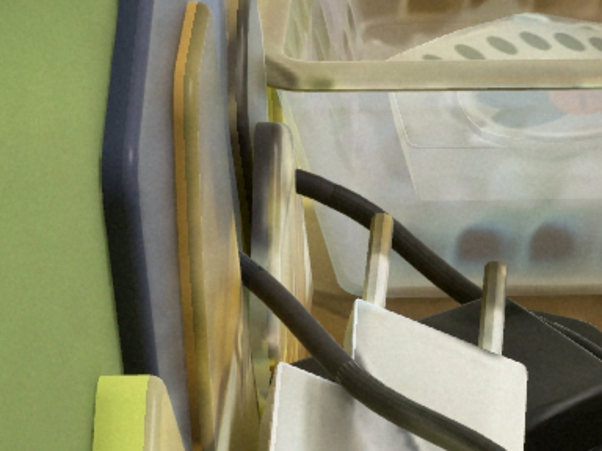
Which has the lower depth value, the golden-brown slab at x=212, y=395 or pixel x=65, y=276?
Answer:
pixel x=65, y=276
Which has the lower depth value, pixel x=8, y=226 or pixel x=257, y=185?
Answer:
pixel x=8, y=226
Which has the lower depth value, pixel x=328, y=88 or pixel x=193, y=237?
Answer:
pixel x=193, y=237
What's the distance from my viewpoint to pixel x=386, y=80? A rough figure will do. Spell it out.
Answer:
twenty-four inches
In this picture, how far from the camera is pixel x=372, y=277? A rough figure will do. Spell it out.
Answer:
twenty-two inches
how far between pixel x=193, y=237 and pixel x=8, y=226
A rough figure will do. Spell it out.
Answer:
five inches
